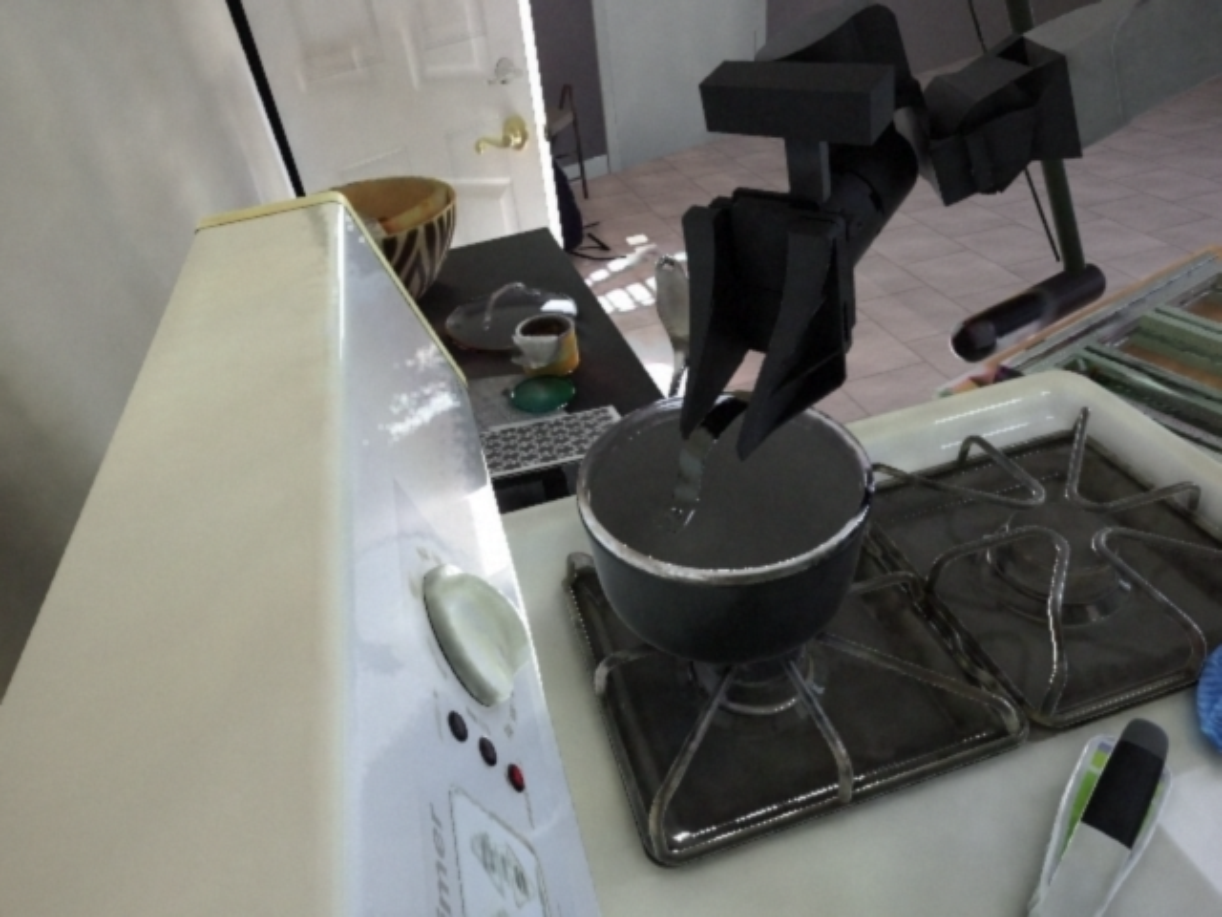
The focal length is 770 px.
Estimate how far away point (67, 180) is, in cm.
60.9
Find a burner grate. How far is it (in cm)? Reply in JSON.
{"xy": [881, 788], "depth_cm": 41.0}
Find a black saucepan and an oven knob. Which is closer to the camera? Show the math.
Black saucepan: pixel (753, 633), depth ≈ 40.9 cm
Oven knob: pixel (487, 671), depth ≈ 24.2 cm
Comparison: 24.2 < 40.9
Closer: oven knob
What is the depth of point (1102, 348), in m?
0.840
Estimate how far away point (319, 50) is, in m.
1.695
